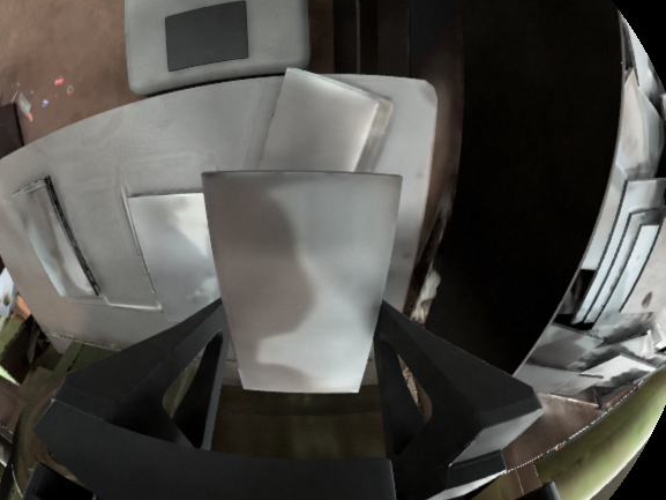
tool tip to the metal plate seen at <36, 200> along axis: 0.054 m.
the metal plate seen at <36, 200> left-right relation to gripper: Left.
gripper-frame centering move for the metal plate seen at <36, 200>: Left: 0.215 m and up: 0.040 m.
